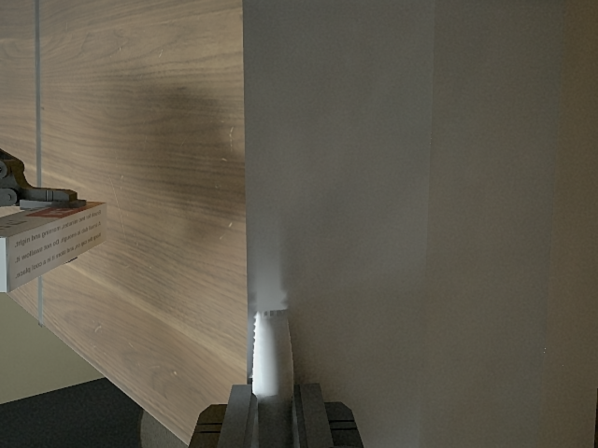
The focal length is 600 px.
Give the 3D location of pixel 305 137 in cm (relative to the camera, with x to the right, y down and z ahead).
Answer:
(0.2, -2.2, 15.1)

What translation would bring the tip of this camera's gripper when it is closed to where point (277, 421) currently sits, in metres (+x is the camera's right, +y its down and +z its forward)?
(0.001, -0.005, -0.006)

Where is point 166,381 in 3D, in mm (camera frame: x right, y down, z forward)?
(-130, 155, 591)

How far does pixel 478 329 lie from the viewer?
0.607ft

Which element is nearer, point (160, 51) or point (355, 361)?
point (355, 361)

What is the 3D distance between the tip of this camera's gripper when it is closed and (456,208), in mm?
81

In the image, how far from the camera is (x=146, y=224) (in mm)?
597

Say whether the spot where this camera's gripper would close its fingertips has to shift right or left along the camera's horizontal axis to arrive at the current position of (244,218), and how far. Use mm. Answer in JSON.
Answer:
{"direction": "left", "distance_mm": 38}

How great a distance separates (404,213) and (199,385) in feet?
1.396

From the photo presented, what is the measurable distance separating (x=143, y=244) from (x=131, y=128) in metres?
0.117

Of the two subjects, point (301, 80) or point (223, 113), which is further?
point (223, 113)

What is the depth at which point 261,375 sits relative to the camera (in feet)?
0.457

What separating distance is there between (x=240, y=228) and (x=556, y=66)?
1.048ft

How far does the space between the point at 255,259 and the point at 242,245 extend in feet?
1.092

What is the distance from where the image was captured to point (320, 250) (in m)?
0.155

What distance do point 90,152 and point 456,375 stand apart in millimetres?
591

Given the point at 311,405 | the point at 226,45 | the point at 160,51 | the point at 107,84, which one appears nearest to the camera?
the point at 311,405

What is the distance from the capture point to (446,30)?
0.166m

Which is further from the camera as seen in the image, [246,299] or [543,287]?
[246,299]

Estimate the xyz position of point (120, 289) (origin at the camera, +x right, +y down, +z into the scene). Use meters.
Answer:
(-0.195, 0.072, 0.653)

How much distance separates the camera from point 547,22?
7.40 inches

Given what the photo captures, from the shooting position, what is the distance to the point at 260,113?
0.146 metres

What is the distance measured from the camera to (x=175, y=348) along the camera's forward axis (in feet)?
1.881

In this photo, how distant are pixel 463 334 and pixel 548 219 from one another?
50 mm

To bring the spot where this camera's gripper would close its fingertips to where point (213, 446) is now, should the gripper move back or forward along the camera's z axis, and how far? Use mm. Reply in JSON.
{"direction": "back", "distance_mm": 21}

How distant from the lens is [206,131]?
504 millimetres

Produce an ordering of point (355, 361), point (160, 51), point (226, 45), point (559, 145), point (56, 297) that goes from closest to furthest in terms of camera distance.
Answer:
point (355, 361)
point (559, 145)
point (226, 45)
point (160, 51)
point (56, 297)
